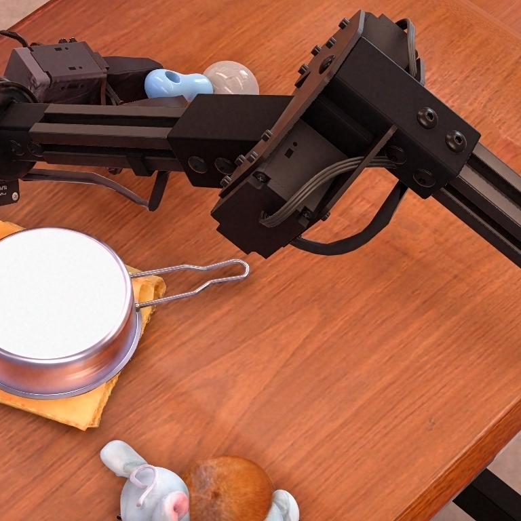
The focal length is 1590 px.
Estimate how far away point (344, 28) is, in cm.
63.9
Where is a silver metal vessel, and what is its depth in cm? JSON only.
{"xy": [55, 309], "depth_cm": 82.0}
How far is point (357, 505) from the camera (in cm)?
79.2
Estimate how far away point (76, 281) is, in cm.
83.1
